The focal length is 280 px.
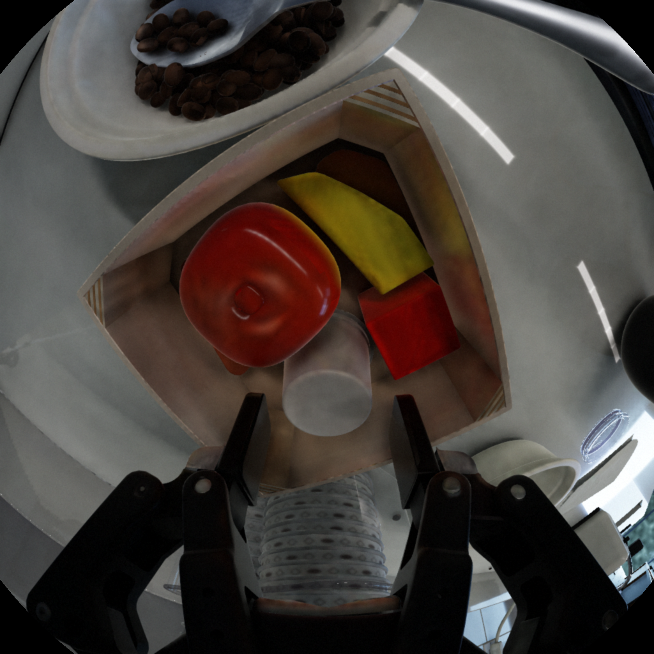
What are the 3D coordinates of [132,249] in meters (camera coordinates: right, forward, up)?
(-0.065, 0.077, 0.026)

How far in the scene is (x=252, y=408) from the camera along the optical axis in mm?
92

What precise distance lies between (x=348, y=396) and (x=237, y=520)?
6.1 cm

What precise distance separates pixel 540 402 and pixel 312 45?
27.1cm

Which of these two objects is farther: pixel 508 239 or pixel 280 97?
pixel 508 239

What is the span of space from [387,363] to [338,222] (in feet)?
0.193

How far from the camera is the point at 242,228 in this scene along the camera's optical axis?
7.1 cm

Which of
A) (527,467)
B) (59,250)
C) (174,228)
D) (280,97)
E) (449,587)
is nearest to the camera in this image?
(449,587)

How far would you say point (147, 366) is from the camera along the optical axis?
9.7 centimetres

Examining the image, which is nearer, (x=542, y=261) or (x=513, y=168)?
(x=513, y=168)

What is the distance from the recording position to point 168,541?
0.060 meters

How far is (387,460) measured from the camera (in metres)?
0.111

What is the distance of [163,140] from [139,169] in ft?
0.238

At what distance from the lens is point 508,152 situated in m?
0.106

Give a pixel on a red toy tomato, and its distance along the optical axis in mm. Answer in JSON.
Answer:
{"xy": [274, 277], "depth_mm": 76}

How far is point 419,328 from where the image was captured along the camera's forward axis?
0.107 meters

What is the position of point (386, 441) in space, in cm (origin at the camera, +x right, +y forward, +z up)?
(2.7, 11.9, -5.2)

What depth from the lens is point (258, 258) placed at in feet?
0.241
